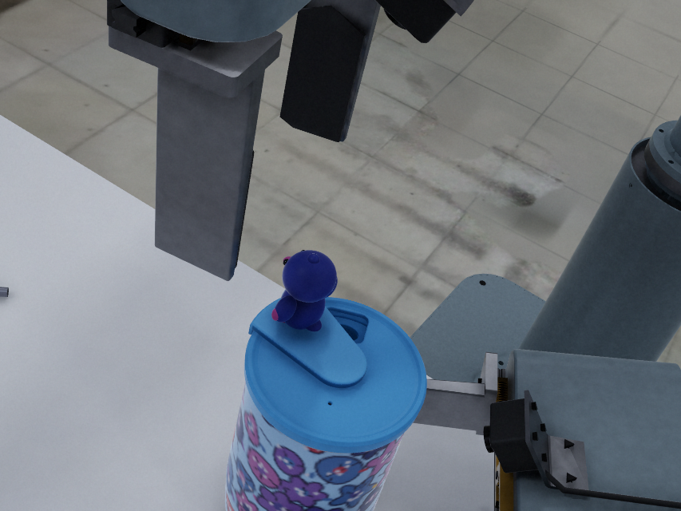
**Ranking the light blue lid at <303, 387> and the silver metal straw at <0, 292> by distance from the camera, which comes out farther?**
The silver metal straw.

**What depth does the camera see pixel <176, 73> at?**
Approximately 21.6 cm.

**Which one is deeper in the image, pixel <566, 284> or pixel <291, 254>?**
Pixel <291, 254>.

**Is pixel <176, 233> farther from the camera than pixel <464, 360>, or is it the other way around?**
Pixel <464, 360>.

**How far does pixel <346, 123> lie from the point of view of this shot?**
Approximately 35.4 cm.

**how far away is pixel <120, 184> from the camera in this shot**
Approximately 209.1 cm.

